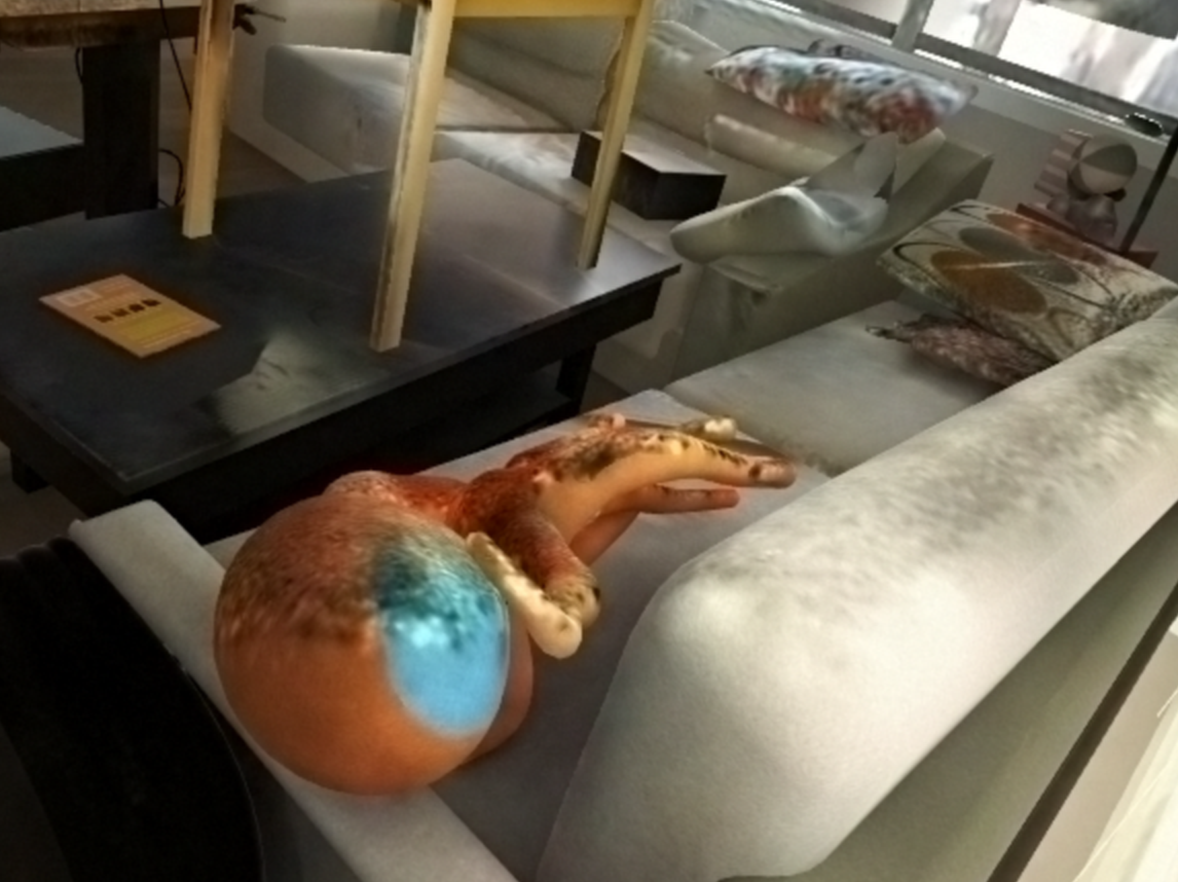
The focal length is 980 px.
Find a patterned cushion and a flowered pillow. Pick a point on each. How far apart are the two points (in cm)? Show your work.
Patterned cushion: pixel (1061, 299), depth ≈ 179.5 cm
Flowered pillow: pixel (800, 91), depth ≈ 245.2 cm
Offset across the image ≈ 67.5 cm
Depth offset = 245.2 - 179.5 = 65.7 cm
Straight-line distance = sqrt(offset across the image^2 + depth offset^2) = sqrt(67.5^2 + 65.7^2) = 94.2 cm
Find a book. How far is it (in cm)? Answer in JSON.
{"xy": [140, 323], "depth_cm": 131.0}
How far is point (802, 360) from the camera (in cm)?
179.6
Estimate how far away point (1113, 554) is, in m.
0.71
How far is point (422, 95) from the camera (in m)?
1.23
